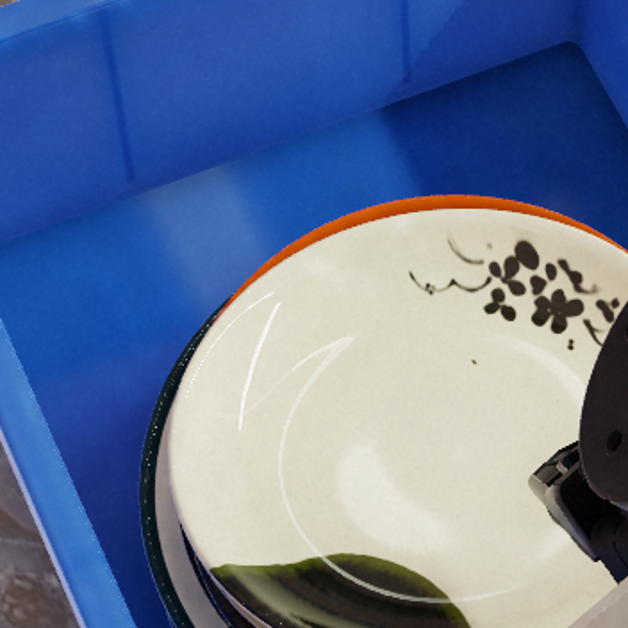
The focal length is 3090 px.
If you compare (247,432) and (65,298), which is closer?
(247,432)

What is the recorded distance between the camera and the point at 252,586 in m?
0.812

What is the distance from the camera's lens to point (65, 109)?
3.049ft

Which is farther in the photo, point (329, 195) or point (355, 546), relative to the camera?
point (329, 195)

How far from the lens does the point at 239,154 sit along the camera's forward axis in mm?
980

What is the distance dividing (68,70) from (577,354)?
0.178 meters

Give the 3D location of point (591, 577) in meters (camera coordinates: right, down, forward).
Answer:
(0.073, 0.069, 0.812)

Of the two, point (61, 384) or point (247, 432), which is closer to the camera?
point (247, 432)

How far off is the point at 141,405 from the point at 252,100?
10.3cm

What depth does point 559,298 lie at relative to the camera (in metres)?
0.867

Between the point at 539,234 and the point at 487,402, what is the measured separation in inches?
2.03

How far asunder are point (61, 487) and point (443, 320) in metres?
0.127

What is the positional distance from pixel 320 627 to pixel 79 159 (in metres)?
0.209

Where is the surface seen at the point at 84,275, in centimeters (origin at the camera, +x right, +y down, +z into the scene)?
(-7.1, -1.2, 96.0)

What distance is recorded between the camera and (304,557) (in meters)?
0.829

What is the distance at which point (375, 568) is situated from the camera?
2.707 feet

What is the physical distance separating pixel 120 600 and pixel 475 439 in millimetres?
115

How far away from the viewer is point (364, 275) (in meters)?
0.878

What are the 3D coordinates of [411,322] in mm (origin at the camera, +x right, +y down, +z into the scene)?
(28, 2, 873)

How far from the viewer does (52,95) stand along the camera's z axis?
92.2cm

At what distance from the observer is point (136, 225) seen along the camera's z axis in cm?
96.9
